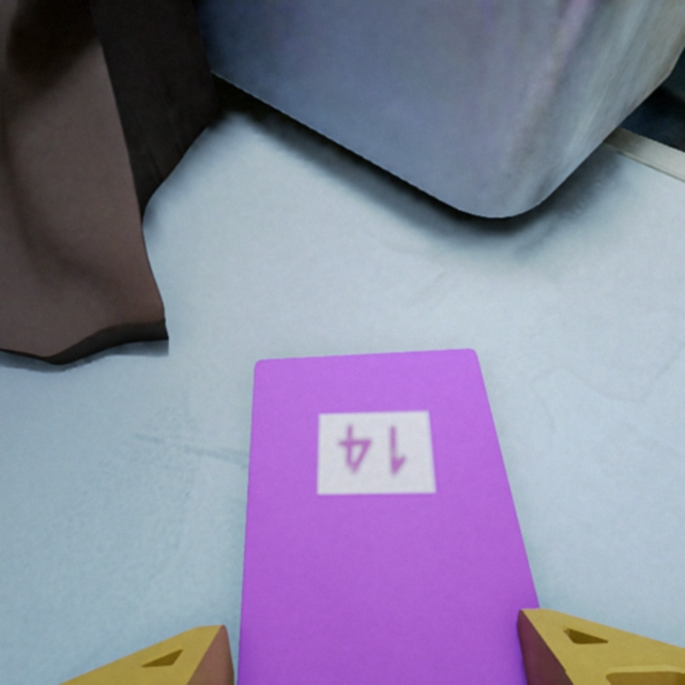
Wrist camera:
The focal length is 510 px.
Depth to the spot at pixel (643, 501), please. Answer in cm. A rough figure will do. Say it as you would aloud.
eleven centimetres
Distance, the spot at pixel (384, 376) to the spot at pixel (106, 126), in cm? A rough figure will do. Say it as you would aloud.
eight centimetres
Estimate the distance from the camera to the spot at pixel (384, 376). Answer in cm. A rough figure will do. Say it as you would aloud.
eleven centimetres
How far does the spot at pixel (341, 487) lie from the point of view of this shot, in cm? A rough figure will do. Say it as you would aloud.
ten centimetres
